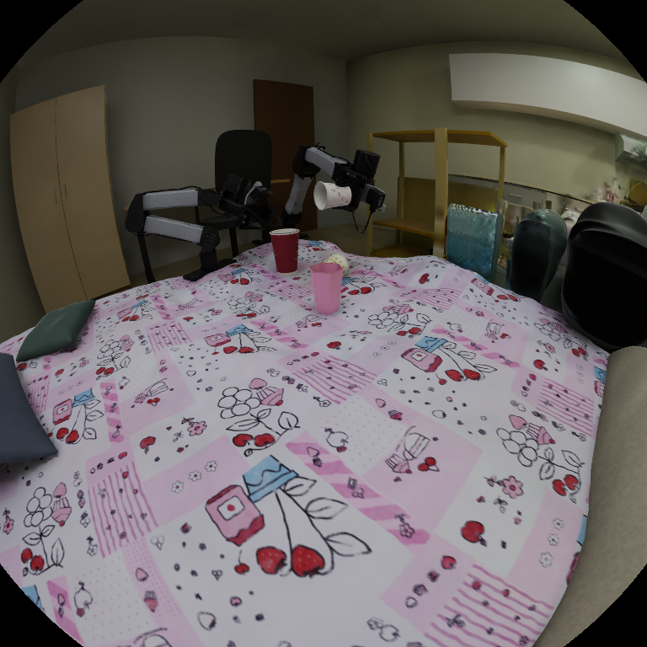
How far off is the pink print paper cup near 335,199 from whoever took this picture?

~23.8 inches.

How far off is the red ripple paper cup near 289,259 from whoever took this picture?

~31.0 inches.

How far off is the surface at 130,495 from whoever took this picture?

~8.2 inches.

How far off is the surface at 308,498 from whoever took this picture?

~8.7 inches.

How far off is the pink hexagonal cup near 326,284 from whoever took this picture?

~21.6 inches.

